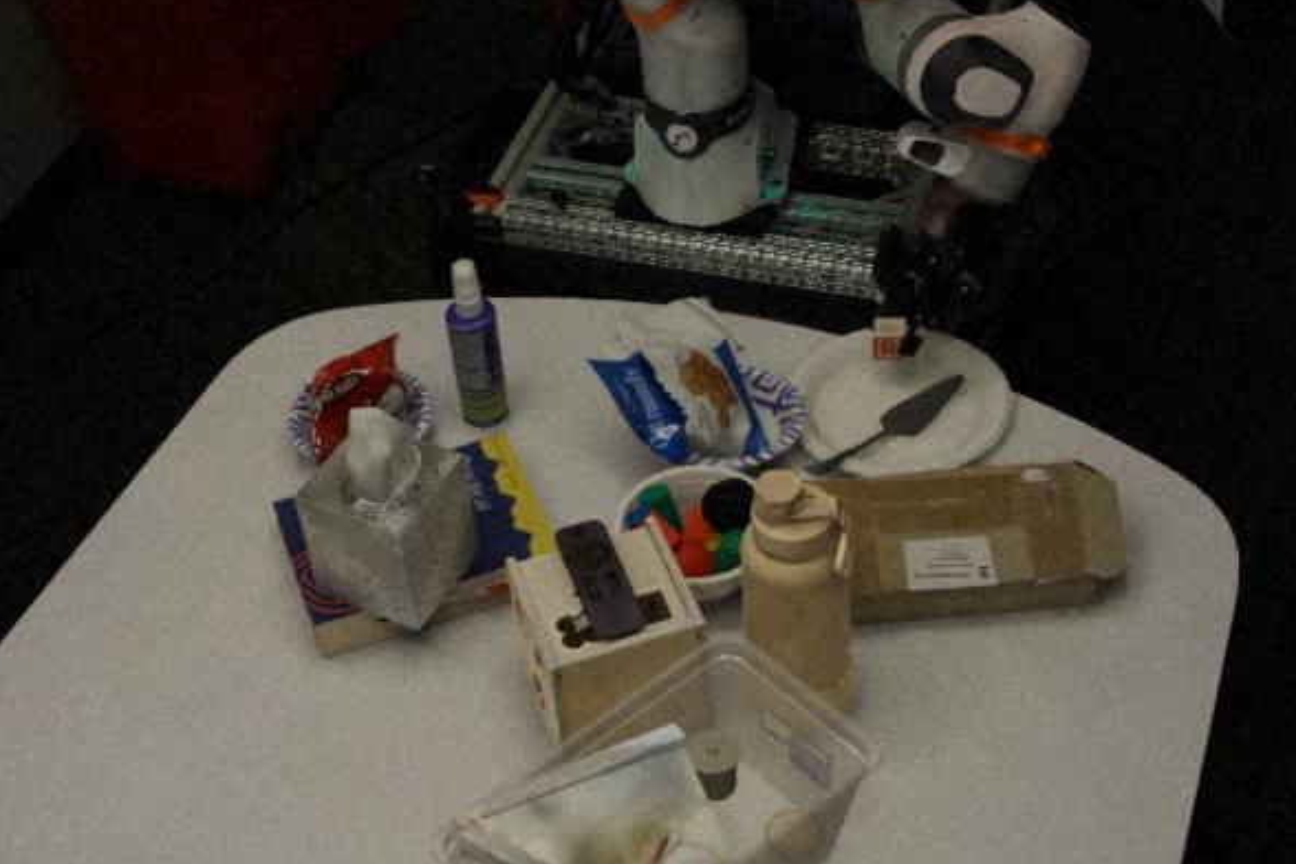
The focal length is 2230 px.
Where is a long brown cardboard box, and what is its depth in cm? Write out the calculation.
Location: (979, 554)
Endpoints: (960, 467), (973, 614)
Span in pixels = sqrt((973 - 960)^2 + (614 - 467)^2) = 148 px
Real span: about 13.6 cm
Distance = focal length * real span / span in pixels = 2230 * 13.6 / 148 = 204.9 cm
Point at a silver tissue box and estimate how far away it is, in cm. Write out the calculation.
Location: (373, 576)
Endpoints: (306, 546), (473, 517)
Span in pixels = sqrt((473 - 306)^2 + (546 - 517)^2) = 169 px
Real span: about 15.7 cm
Distance = focal length * real span / span in pixels = 2230 * 15.7 / 169 = 207.2 cm
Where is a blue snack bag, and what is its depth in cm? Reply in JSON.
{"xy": [682, 389], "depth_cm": 219.4}
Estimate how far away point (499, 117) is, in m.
2.630
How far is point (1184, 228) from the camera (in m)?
3.606
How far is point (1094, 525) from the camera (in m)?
2.023
